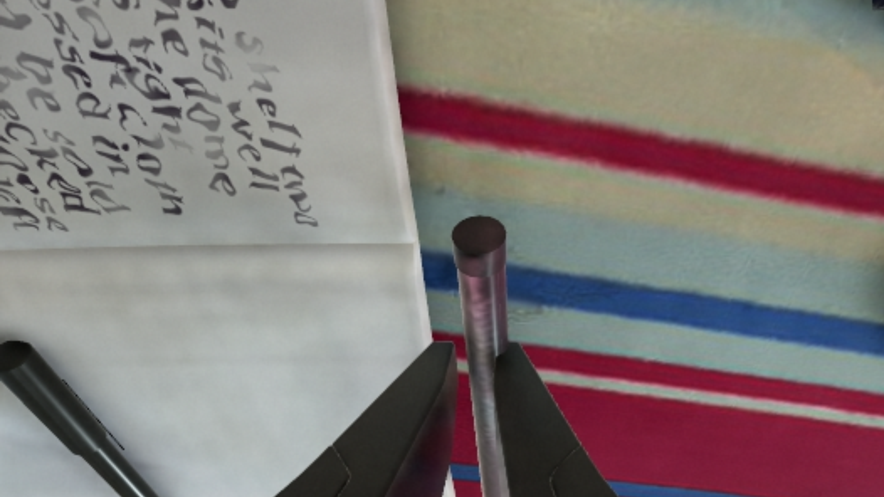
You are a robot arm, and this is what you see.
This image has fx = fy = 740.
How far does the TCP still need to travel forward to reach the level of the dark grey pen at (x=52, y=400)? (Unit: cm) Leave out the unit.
1.8
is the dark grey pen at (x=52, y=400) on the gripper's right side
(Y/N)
N
